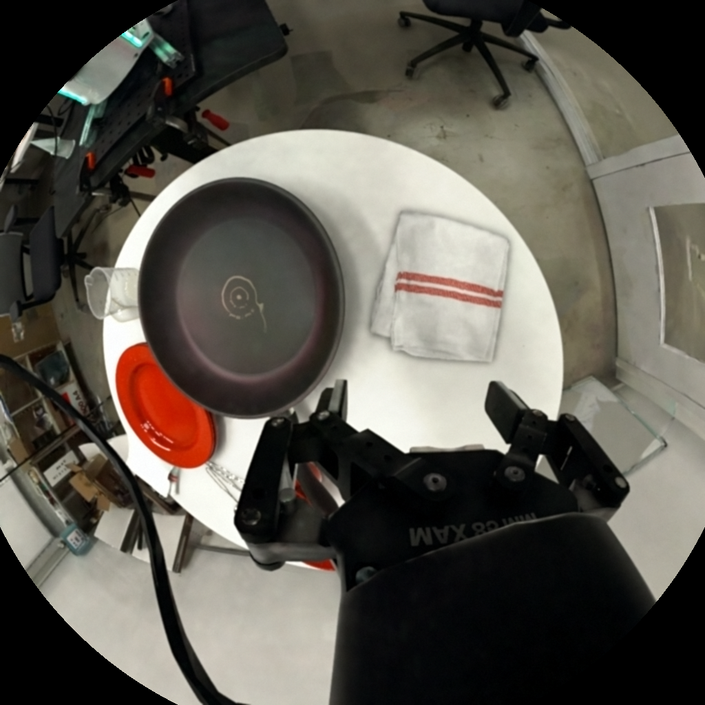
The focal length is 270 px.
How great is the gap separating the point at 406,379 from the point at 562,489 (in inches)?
11.75

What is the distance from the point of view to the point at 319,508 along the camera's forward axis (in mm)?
347

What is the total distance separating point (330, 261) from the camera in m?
0.282

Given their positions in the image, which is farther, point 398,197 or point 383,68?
point 383,68

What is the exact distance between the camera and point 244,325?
1.180ft

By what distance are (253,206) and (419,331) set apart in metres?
0.269

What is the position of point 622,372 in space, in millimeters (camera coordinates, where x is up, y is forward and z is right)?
(-107, 954, 1470)

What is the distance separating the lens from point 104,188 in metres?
0.276

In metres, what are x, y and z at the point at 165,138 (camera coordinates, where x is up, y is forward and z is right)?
(0.427, 0.327, -0.373)

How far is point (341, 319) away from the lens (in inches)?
11.28

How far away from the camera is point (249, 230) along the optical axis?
1.043ft

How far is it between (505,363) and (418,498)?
34.0 centimetres

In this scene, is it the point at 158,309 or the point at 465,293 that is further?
the point at 158,309

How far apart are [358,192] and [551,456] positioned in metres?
0.328

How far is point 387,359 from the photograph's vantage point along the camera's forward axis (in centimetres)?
35.6

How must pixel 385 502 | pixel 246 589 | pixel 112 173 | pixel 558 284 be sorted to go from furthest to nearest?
pixel 558 284 > pixel 246 589 > pixel 112 173 > pixel 385 502

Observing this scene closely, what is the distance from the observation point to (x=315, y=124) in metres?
0.845
